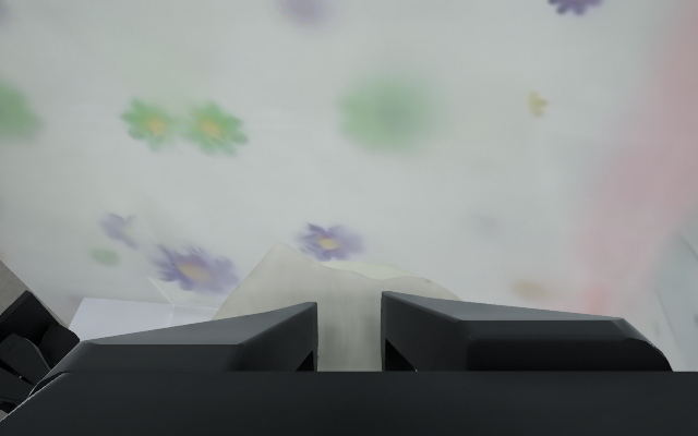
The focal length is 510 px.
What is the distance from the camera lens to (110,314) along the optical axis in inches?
23.75

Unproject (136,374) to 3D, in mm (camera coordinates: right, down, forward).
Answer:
(-20, 15, 47)

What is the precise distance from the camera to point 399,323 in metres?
0.09

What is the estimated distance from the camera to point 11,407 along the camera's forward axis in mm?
386

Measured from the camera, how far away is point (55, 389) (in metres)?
0.04

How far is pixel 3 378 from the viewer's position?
35.5 cm

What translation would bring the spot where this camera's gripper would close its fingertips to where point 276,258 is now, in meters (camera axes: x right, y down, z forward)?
(-0.022, -0.014, 0.027)

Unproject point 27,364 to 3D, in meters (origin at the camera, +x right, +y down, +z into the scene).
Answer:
(-0.231, 0.105, 0.366)

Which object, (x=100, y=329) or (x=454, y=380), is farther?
(x=100, y=329)

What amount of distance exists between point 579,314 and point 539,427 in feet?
0.06

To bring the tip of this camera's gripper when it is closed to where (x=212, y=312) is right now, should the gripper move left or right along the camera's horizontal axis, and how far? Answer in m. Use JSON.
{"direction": "left", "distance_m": 0.161}

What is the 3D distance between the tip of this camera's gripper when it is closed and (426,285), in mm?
34

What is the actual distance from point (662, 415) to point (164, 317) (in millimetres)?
613

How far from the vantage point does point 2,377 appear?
0.35 metres

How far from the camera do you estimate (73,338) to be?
42.9 cm

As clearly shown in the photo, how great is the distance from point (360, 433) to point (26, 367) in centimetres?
40.7

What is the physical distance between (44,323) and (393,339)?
419mm

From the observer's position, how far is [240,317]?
82mm

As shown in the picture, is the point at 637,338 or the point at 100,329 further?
the point at 100,329

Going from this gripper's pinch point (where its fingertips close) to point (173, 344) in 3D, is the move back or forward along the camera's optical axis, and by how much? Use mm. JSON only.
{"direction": "back", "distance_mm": 75}

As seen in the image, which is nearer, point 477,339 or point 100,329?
point 477,339

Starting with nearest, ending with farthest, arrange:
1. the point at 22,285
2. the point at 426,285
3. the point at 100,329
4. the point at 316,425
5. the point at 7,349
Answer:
the point at 316,425
the point at 426,285
the point at 7,349
the point at 100,329
the point at 22,285

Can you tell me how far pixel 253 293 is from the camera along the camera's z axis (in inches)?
5.91

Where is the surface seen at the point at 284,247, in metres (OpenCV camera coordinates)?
(-0.020, 0.009, 0.156)

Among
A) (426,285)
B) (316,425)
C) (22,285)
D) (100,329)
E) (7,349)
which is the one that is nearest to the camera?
(316,425)

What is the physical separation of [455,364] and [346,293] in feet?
0.32
